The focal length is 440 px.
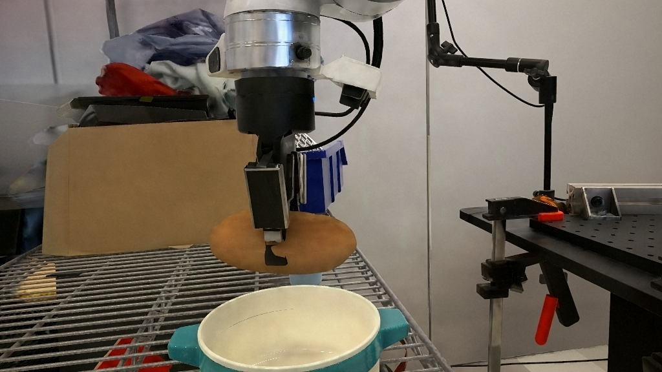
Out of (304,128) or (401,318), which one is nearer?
(401,318)

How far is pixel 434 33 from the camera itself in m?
0.865

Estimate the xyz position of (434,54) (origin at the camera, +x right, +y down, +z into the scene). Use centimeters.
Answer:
(20.3, -25.8, 86.6)

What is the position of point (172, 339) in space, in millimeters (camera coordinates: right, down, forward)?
(-106, 102, 295)

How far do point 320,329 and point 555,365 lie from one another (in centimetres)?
159.4

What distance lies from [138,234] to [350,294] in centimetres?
50.1

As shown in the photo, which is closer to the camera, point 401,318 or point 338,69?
point 401,318

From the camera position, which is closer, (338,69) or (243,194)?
(338,69)

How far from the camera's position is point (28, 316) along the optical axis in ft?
1.588

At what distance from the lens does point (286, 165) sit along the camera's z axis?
41.0cm

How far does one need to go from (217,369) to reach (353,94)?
22.6 cm

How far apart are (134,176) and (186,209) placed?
0.343 ft

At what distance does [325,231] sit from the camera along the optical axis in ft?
1.355

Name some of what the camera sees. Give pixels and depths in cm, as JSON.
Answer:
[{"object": "brown bread loaf", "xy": [324, 254], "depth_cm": 41.2}]

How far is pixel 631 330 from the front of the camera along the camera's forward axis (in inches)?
19.50

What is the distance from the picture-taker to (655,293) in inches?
14.84

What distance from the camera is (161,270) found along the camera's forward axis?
61.8cm

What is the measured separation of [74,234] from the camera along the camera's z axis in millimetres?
703
